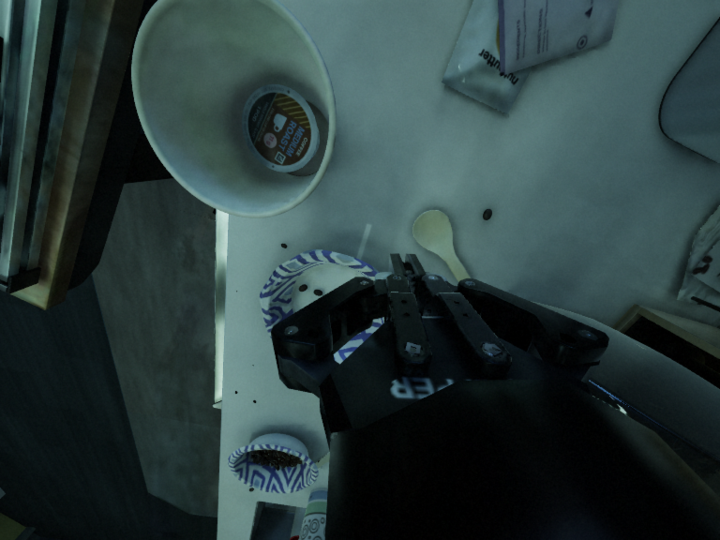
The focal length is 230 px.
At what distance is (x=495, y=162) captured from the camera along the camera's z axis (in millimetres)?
210

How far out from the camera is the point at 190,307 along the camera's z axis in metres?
1.34

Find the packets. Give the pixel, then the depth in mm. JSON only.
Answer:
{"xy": [474, 45], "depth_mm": 171}

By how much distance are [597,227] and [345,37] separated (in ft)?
0.96

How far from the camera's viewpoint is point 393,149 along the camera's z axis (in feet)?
0.68

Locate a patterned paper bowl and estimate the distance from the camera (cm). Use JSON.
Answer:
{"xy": [257, 472], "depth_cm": 41.9}

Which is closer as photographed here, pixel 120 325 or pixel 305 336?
pixel 305 336

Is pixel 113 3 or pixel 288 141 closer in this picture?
pixel 288 141

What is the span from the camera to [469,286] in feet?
0.39

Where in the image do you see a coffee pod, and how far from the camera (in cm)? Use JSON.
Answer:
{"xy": [277, 116], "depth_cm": 15.0}

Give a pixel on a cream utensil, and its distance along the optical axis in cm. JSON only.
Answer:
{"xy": [432, 230], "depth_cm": 23.6}

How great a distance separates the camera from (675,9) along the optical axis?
0.541ft

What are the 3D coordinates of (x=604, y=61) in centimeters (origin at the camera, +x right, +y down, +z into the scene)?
(18.9, -16.2, 17.8)

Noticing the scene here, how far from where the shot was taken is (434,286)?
11.8 centimetres

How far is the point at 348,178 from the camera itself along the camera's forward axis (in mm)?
218

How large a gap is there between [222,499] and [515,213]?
2.587 feet

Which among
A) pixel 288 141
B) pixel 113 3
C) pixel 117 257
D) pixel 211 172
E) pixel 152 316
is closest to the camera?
pixel 211 172

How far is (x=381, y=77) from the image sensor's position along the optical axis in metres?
0.18

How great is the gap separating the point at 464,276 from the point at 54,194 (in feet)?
1.85

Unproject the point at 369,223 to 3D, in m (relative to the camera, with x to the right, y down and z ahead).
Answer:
(0.010, -0.048, 0.237)

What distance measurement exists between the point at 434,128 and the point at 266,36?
142 mm
